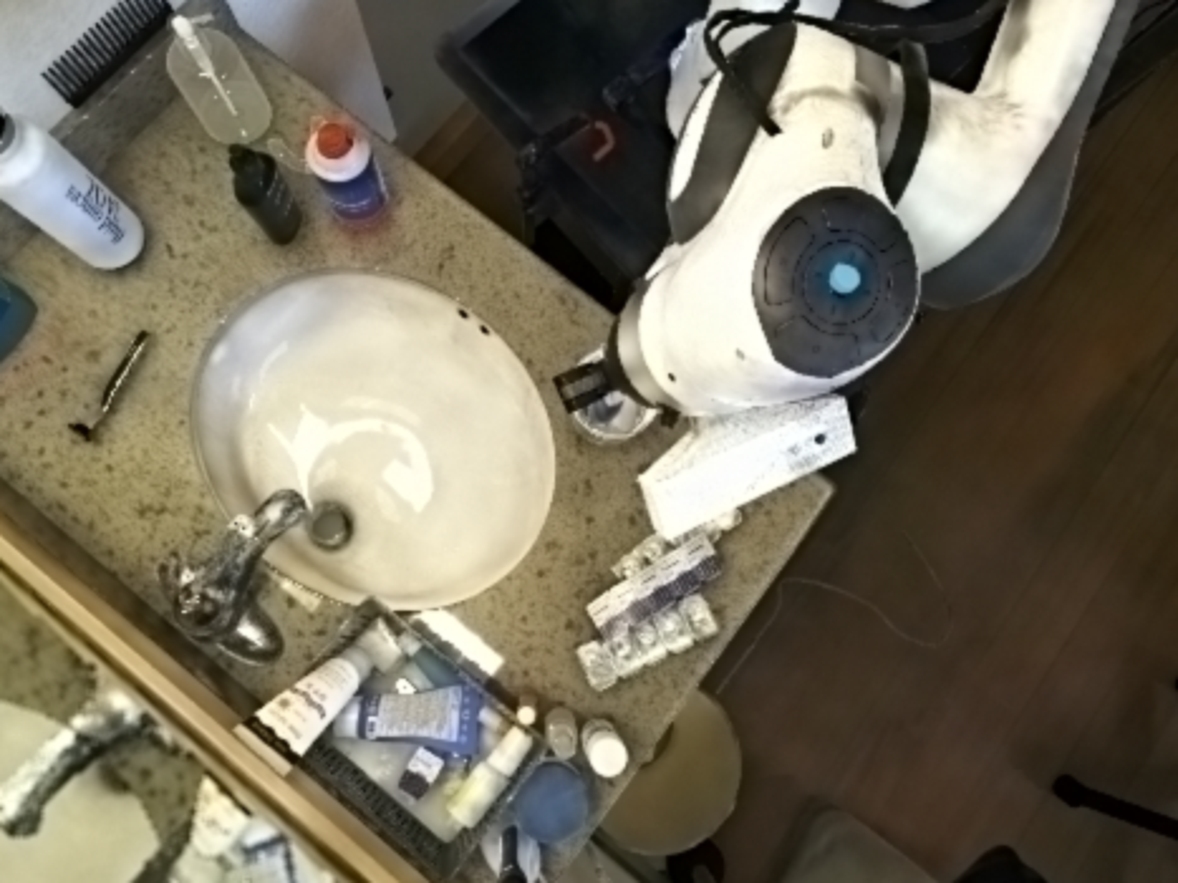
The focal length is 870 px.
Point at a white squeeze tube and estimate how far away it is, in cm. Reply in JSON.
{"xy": [324, 695], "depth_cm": 81.0}
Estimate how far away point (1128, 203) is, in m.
2.027
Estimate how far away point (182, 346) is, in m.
0.950
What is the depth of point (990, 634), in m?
1.803
